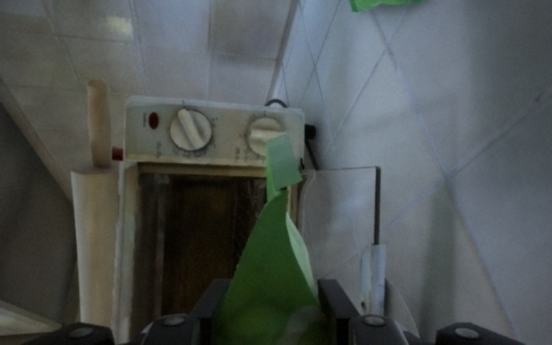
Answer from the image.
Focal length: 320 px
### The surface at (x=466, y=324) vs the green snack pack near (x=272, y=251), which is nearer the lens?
the surface at (x=466, y=324)

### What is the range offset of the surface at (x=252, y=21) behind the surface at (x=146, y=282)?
approx. 9.7 cm

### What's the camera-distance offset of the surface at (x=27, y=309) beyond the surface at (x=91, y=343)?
approx. 61.9 cm

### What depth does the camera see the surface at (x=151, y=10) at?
approx. 45.9 cm

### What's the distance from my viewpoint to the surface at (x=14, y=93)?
approx. 56.0 cm

